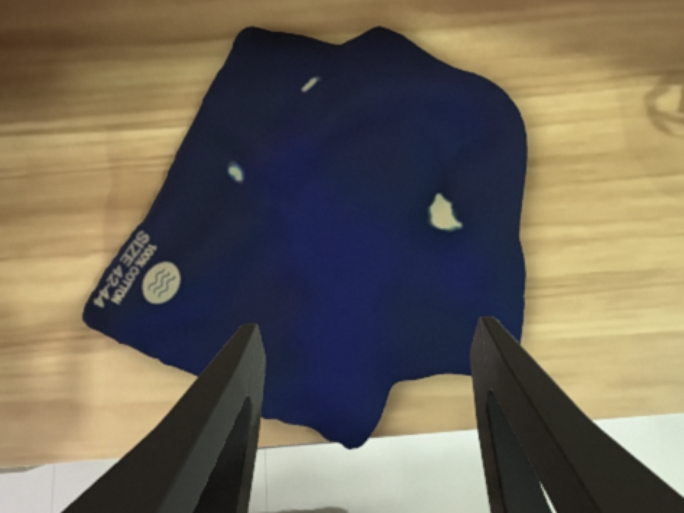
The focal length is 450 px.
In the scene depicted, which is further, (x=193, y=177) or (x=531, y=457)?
(x=193, y=177)

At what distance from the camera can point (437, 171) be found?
321 mm

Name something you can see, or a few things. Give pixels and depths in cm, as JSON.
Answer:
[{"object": "navy shirt", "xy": [255, 213], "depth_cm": 32.2}]

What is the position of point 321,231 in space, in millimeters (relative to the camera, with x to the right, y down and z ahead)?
(-14, -18, 316)

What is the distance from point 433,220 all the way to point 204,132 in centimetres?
18.1

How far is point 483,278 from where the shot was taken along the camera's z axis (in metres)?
0.301

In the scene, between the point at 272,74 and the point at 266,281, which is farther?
the point at 272,74

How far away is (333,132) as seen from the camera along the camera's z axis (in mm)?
335

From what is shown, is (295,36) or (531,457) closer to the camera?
(531,457)

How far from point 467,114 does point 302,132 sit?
12.3 cm

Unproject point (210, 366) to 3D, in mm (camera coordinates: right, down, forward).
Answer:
(-24, 20, 83)

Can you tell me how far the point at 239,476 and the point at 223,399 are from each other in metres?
0.022

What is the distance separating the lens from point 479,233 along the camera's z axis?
1.004 ft

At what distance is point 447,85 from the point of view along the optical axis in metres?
0.335

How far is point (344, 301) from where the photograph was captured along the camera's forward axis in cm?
30.3

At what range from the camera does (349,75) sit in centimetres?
34.4

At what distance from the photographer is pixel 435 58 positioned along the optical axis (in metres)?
0.348

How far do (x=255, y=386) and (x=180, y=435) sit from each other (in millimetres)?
31
